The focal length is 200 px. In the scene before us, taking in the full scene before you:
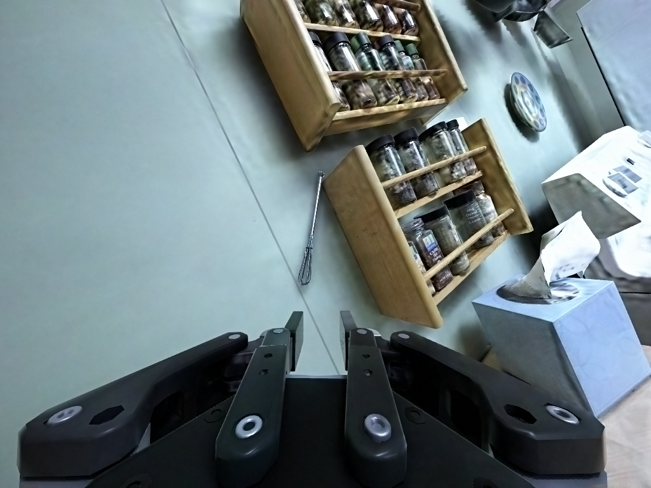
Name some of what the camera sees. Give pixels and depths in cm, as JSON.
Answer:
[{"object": "wooden spice shelf", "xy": [369, 211], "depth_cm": 24.1}, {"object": "whisk", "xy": [320, 179], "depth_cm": 30.0}, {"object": "white tissue", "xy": [575, 233], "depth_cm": 28.6}, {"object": "blue tissue box", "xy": [596, 357], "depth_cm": 24.2}]

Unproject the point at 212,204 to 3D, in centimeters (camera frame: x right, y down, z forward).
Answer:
(-13.8, -4.8, 23.9)

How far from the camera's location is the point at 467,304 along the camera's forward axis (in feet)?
1.331

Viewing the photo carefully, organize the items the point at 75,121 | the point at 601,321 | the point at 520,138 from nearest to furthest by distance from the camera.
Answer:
1. the point at 75,121
2. the point at 601,321
3. the point at 520,138

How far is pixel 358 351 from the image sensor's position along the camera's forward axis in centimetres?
6.9

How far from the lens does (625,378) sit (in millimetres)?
248

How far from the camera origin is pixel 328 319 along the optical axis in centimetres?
27.7

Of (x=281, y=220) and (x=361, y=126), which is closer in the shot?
(x=281, y=220)

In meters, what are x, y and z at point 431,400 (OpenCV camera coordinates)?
(0.044, 0.064, 0.080)

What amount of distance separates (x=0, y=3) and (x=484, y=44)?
1.082 meters

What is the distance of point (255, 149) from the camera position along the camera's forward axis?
0.273 m

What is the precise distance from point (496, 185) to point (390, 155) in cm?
25.5

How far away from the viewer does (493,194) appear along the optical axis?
1.267ft

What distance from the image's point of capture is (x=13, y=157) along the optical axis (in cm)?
17.9

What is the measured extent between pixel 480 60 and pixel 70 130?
99.2cm

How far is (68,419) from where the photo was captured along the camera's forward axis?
4.6 centimetres

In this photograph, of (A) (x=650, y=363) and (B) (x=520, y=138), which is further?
(B) (x=520, y=138)

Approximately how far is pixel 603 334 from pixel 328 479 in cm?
41.1
